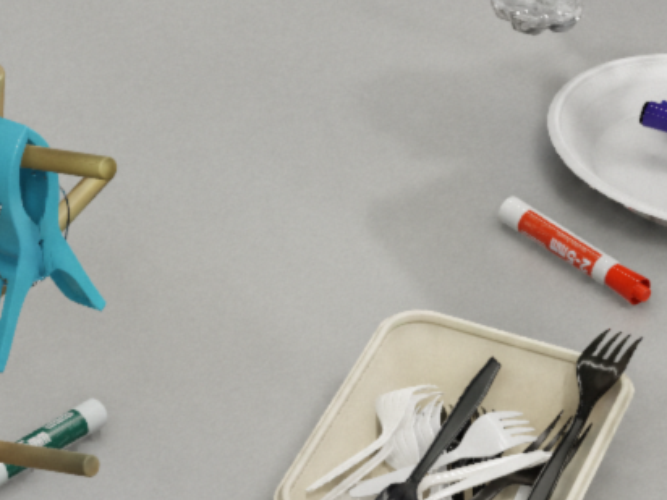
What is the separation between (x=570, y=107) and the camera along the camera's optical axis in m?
2.20

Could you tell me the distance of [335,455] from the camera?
185.6 cm

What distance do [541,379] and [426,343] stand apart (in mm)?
71

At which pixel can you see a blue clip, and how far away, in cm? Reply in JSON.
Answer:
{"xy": [16, 256], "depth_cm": 156.8}

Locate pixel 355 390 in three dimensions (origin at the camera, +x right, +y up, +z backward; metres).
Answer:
(0.012, -0.081, -1.887)

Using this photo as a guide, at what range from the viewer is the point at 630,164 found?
218.7cm

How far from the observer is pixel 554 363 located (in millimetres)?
1928

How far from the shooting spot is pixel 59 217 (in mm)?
1646

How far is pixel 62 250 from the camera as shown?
5.208 feet

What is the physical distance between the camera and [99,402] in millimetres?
1896

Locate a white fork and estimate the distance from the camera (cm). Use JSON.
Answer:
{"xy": [486, 429], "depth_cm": 188.7}

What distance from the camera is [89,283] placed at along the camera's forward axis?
1.61m

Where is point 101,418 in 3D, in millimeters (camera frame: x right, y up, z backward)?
(-134, -97, -1893)
